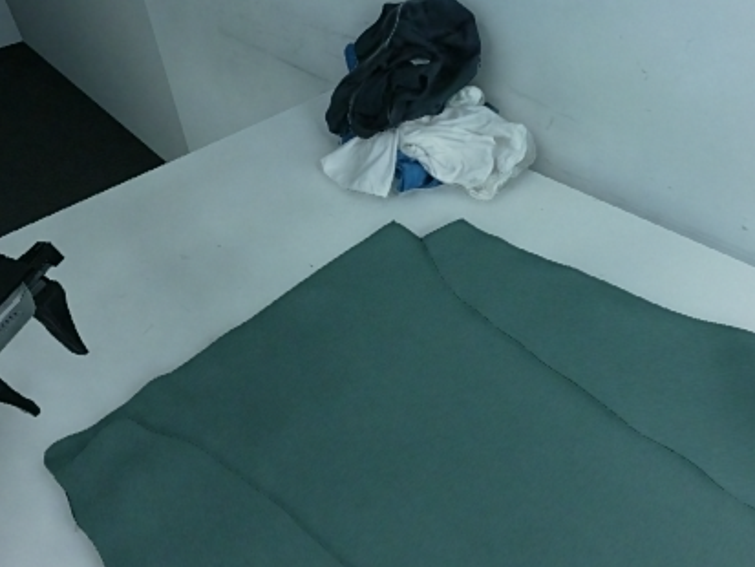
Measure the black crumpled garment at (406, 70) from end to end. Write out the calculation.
Physical span ≈ 23.3 cm
Edges: (356, 135), (458, 3)
Span in pixels = sqrt((458 - 356)^2 + (135 - 3)^2) = 167 px
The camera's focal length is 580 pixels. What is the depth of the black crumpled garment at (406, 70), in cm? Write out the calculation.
Depth = focal length * physical span / span in pixels = 580 * 23.3 / 167 = 80.9 cm
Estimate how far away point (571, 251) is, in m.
0.705
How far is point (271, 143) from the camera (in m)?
1.014
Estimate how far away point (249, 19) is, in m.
1.358
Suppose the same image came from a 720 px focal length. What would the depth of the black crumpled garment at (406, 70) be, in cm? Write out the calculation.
Depth = focal length * physical span / span in pixels = 720 * 23.3 / 167 = 100.5 cm
